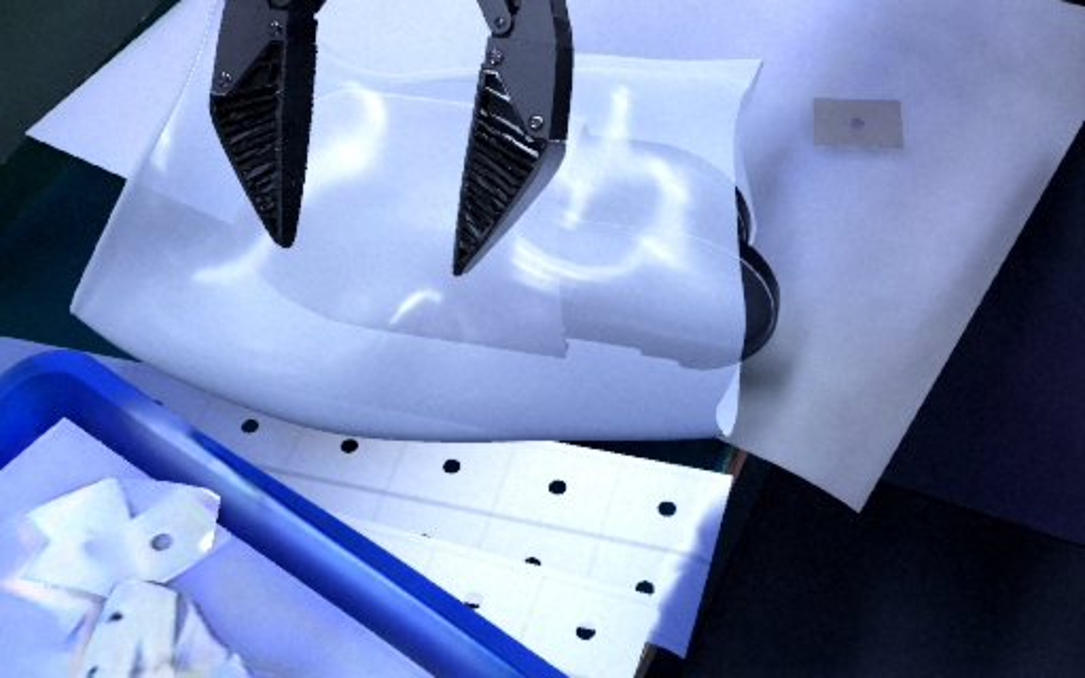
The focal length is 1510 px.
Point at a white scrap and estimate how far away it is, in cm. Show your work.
Pixel: (87, 543)
Edges: (36, 528), (209, 546)
Size in the image = sqrt((209 - 36)**2 + (546 - 528)**2) = 174 px
Real size ~ 7.6 cm
Distance from the camera = focal length * real size / size in the image = 1510 * 7.6 / 174 = 66.0 cm
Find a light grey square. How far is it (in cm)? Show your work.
Pixel: (836, 115)
Edges: (813, 122), (902, 122)
Size in the image = 902 - 813 = 89 px
Real size ~ 4.5 cm
Distance from the camera = focal length * real size / size in the image = 1510 * 4.5 / 89 = 76.3 cm
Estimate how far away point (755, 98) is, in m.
0.808
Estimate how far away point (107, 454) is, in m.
0.665
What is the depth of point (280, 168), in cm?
50.5
